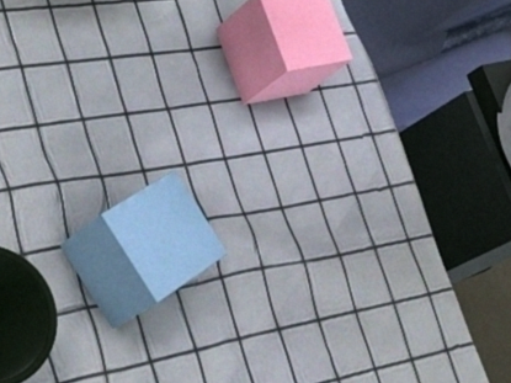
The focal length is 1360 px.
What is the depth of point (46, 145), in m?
1.00
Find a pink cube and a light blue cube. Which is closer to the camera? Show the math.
Pink cube: at (261, 51), depth ≈ 107.8 cm
Light blue cube: at (111, 258), depth ≈ 92.8 cm
Compare the depths: 92.8 < 107.8
Closer to the camera: light blue cube
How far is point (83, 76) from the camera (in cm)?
104.0
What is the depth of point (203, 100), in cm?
108.9
